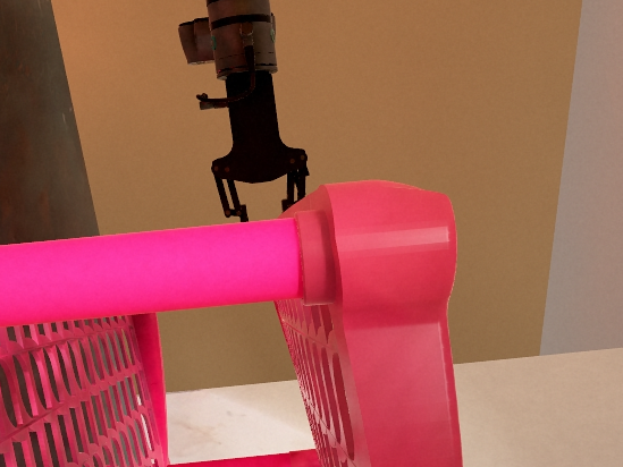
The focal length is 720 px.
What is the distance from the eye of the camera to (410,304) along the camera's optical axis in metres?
0.214

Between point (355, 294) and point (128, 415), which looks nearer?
point (355, 294)

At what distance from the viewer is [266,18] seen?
63.7 cm

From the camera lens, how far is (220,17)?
62.8cm

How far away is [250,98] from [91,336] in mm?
254

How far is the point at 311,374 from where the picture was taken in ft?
1.202

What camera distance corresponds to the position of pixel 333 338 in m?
0.262

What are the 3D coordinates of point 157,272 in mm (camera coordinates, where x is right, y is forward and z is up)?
(-46, 212, -12)

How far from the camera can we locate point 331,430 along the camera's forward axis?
1.040 ft

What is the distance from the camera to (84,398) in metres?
0.549

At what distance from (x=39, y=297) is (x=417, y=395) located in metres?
0.116

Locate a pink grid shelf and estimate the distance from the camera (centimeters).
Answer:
(402, 399), 21.1 centimeters

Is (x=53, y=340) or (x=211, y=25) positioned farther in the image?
(x=211, y=25)

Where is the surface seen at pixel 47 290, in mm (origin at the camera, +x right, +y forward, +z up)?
(-79, 210, -17)

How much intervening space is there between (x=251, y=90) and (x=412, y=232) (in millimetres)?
426

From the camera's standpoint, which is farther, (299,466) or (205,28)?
(299,466)

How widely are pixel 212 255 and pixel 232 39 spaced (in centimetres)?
45.1

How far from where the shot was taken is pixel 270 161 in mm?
654
